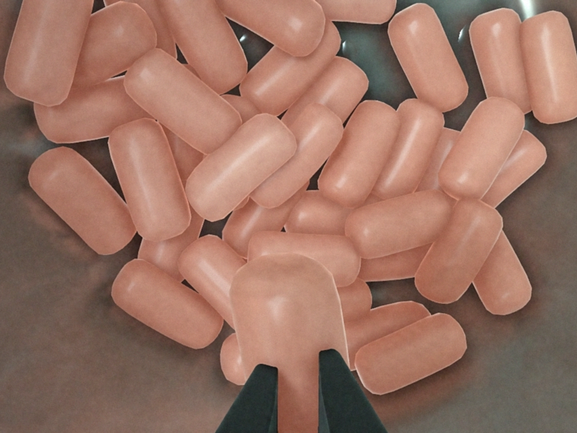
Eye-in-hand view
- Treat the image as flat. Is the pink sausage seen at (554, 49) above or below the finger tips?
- Above
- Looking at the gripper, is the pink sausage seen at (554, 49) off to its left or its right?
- Right
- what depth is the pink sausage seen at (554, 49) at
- About 23.0 centimetres
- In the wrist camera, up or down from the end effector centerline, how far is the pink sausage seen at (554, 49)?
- Up 1.7 centimetres
